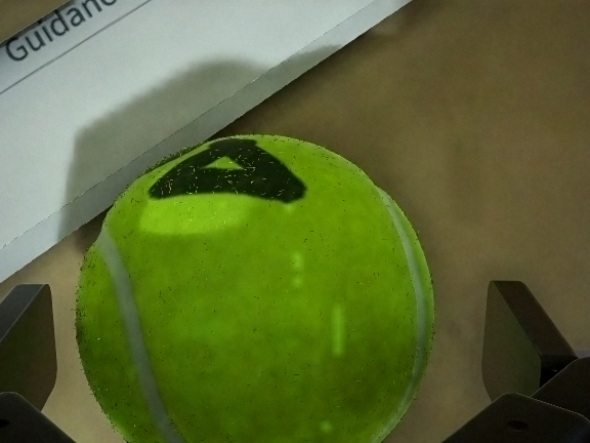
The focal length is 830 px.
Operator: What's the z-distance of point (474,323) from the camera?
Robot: About 19.1cm.
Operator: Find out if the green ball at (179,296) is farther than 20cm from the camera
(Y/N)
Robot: N.
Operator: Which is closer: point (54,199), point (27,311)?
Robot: Point (27,311).
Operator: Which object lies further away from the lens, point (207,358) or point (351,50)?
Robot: Point (351,50).
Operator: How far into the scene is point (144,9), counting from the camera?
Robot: About 19.4cm.
